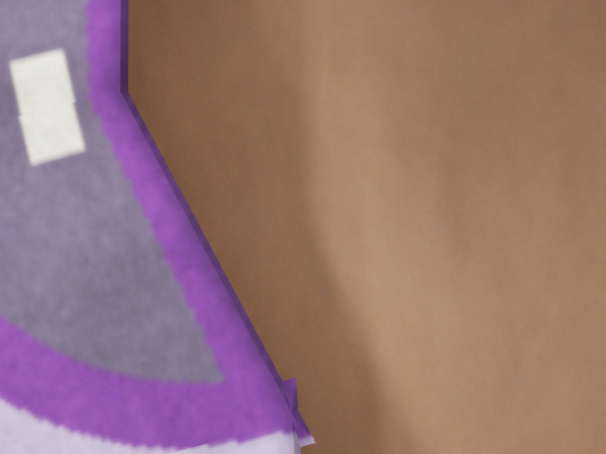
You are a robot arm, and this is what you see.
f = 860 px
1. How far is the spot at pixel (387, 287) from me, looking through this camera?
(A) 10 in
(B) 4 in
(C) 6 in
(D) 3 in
(A) 10 in
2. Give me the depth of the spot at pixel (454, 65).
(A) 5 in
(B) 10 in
(B) 10 in
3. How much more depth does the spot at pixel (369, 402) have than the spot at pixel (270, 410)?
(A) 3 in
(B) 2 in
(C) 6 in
(A) 3 in
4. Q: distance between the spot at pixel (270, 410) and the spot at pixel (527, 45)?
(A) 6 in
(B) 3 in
(A) 6 in
